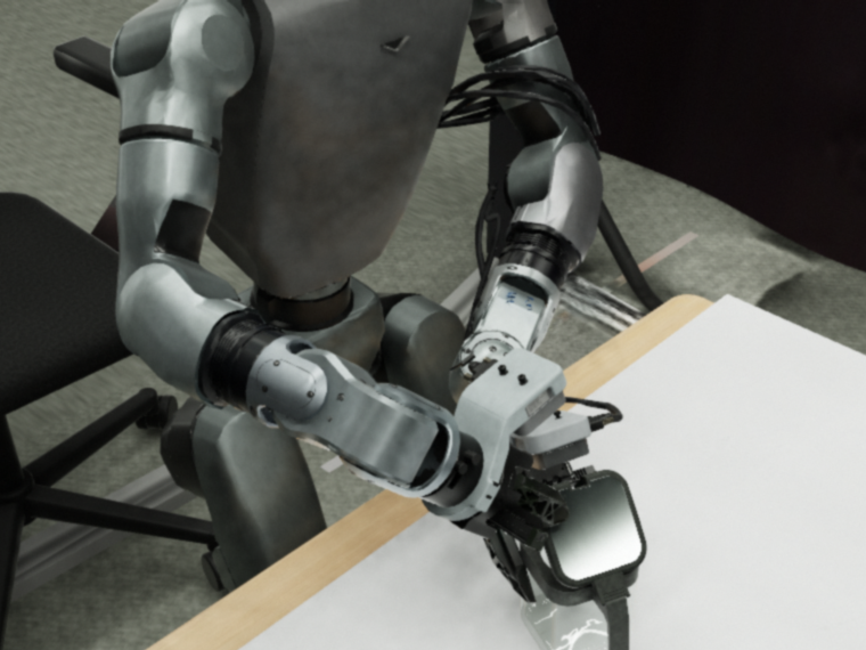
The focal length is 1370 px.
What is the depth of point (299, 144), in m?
1.010
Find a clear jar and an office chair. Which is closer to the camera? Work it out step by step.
Clear jar: pixel (581, 593), depth ≈ 97.1 cm
Office chair: pixel (6, 277), depth ≈ 179.7 cm
Depths: 97.1 < 179.7
Closer to the camera: clear jar
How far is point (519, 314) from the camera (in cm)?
107.0
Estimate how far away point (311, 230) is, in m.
1.098
